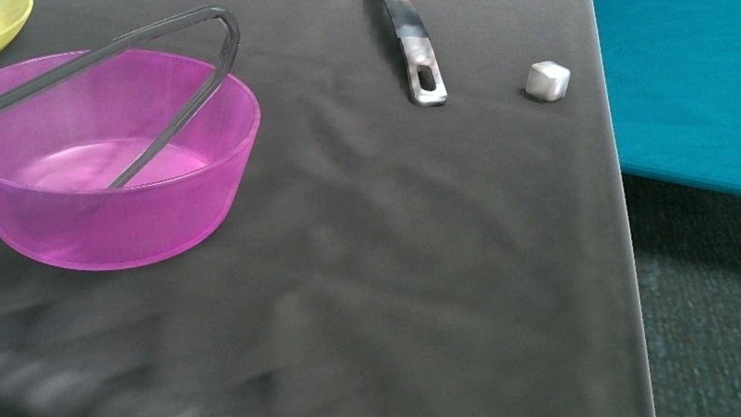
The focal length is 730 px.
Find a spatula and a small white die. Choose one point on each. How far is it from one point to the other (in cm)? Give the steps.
Spatula: pixel (417, 44), depth ≈ 44.3 cm
Small white die: pixel (545, 85), depth ≈ 41.7 cm
Offset across the image ≈ 7.6 cm
Depth offset = 44.3 − 41.7 = 2.6 cm
Distance = √(offset across the image² + depth offset²) = √(7.6² + 2.6²) = 8.0 cm
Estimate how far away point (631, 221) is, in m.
1.34
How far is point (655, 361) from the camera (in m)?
1.04
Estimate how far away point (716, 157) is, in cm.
108.4
